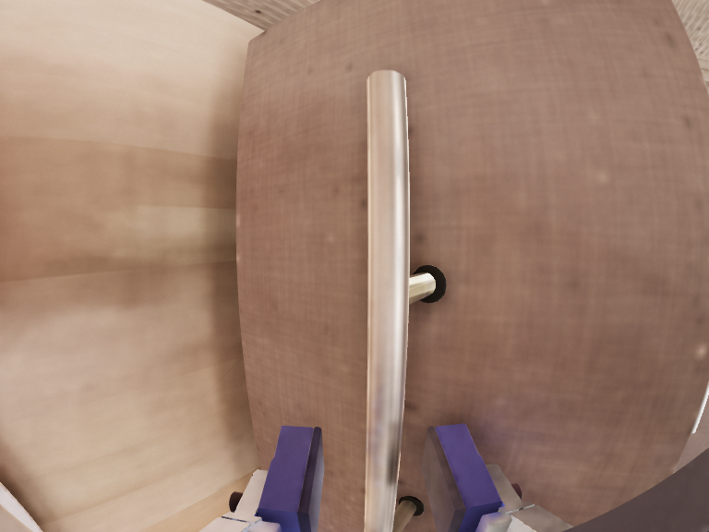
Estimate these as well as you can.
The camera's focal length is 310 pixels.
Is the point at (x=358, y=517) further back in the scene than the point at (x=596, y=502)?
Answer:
yes
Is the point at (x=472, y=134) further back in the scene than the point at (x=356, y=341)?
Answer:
no
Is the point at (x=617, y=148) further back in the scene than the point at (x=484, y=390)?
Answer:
no
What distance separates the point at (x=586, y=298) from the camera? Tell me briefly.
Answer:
That's 7.1 cm.
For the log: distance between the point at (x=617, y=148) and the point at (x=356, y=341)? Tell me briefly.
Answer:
Straight line: 10.9 cm.
